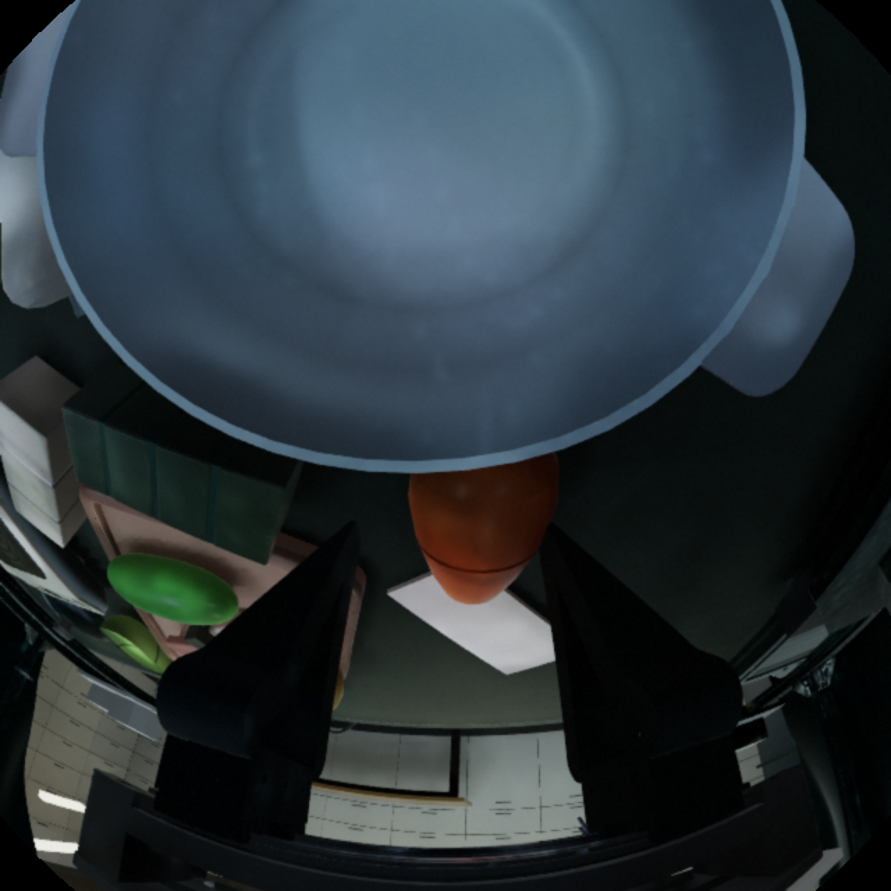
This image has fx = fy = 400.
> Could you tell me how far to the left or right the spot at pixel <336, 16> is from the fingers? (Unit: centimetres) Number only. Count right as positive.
-2.7
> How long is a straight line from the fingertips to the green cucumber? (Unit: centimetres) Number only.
13.2
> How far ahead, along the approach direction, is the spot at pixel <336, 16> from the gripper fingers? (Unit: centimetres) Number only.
2.3
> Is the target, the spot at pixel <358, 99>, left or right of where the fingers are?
left
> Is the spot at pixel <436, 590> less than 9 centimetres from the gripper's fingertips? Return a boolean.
true
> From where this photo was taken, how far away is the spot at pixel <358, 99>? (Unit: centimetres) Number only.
6.6
